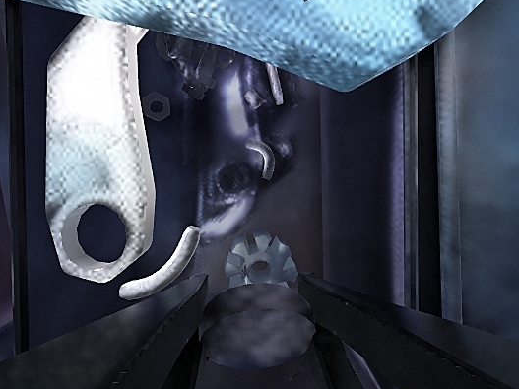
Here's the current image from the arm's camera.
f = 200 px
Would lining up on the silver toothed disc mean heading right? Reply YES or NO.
YES
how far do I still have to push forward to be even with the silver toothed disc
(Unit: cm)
about 2.3 cm
